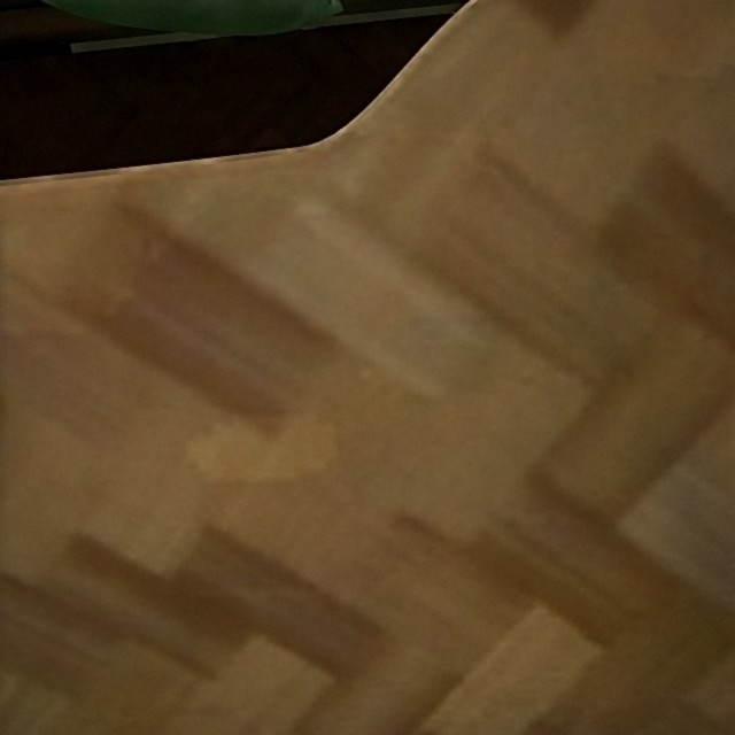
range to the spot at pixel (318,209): 11.0 cm
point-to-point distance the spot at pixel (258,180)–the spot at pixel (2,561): 8.2 cm
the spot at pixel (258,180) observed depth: 10.8 cm
